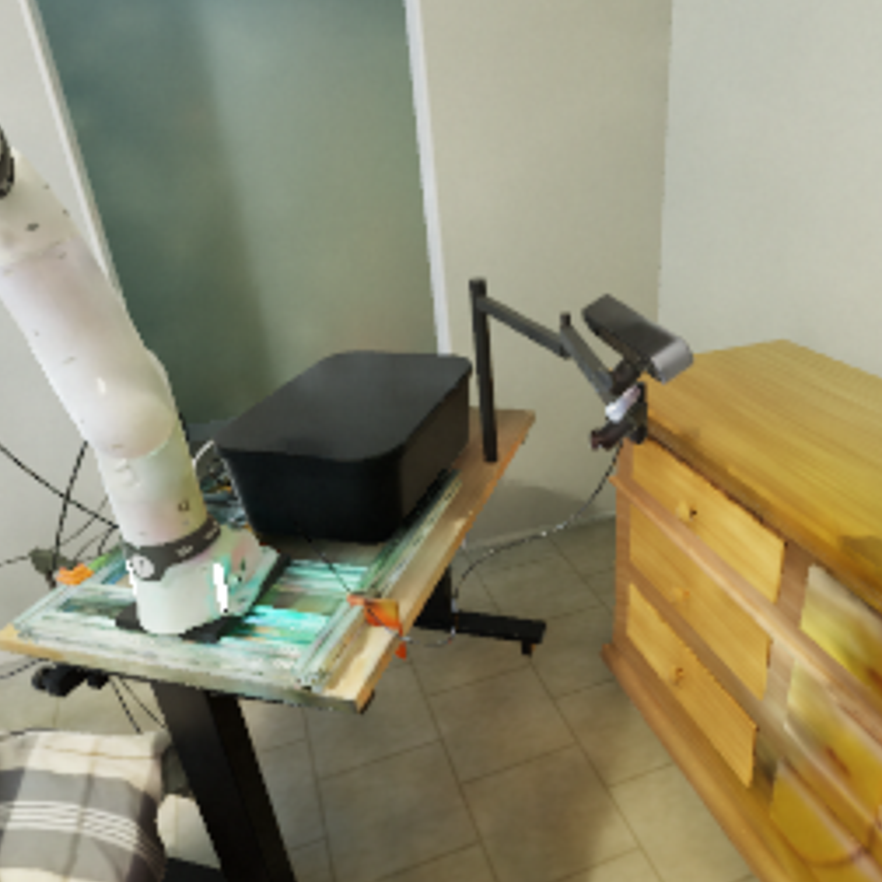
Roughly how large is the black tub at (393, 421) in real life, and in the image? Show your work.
True size: about 48.3 cm
Edges: (214, 440), (461, 452)
Size in the image = sqrt((461 - 214)^2 + (452 - 440)^2) = 247 px
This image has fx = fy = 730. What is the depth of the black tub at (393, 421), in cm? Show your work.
Distance = focal length * true size / size in the image = 730 * 48.3 / 247 = 142.7 cm
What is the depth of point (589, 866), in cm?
152.9
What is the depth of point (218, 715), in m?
1.110
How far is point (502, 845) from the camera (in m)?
1.578
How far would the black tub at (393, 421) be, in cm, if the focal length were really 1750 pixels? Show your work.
Distance = focal length * true size / size in the image = 1750 * 48.3 / 247 = 342.2 cm
